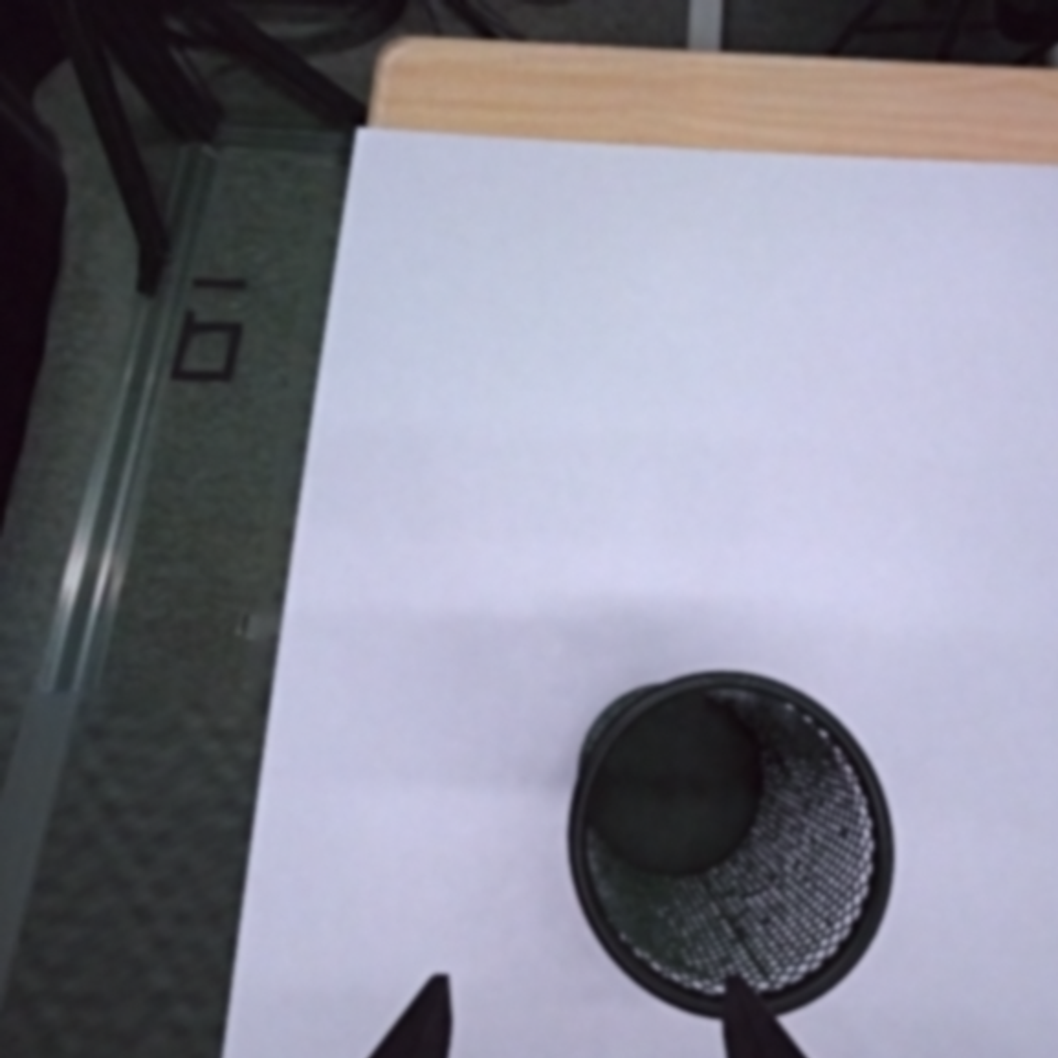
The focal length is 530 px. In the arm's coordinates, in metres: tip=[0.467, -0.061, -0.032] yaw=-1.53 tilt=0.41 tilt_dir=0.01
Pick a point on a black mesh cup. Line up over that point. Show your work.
Black mesh cup: at (686, 813)
Where the gripper would land: (585, 907)
Gap right in the picture ≈ 0.046 m
Gap up in the picture ≈ 0.001 m
Picture right, in the arm's axes = (cos(yaw), sin(yaw)) = (cos(-1.53), sin(-1.53)) = (0.041, -0.999)
Picture up, in the arm's axes = (-sin(yaw), cos(yaw)) = (0.999, 0.041)
Move = gap right · picture right + gap up · picture up = 0.046 · (0.041, -0.999) + 0.001 · (0.999, 0.041) = (0.003, -0.046) m
Target = tip + move = (0.467, -0.061) + (0.003, -0.046) = (0.470, -0.107) m
Distance to move = √(0.003² + (-0.046)²) = 0.046 m
Lined up before moving (within 0.02 m)? 0.046 ≥ 0.02, so no
